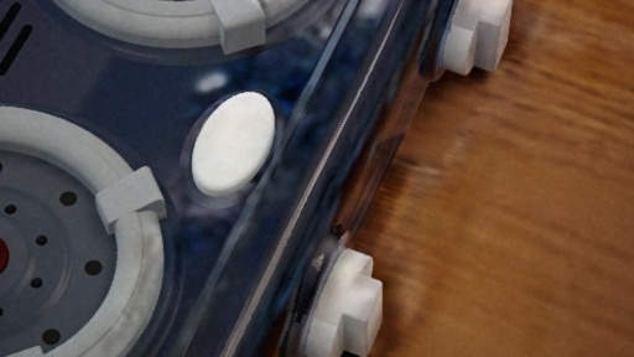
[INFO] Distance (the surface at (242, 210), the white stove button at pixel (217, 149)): 16 millimeters
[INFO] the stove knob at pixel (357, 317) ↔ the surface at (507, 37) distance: 108 millimeters
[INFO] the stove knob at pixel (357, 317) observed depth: 466 millimeters
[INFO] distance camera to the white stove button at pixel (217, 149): 472 millimeters
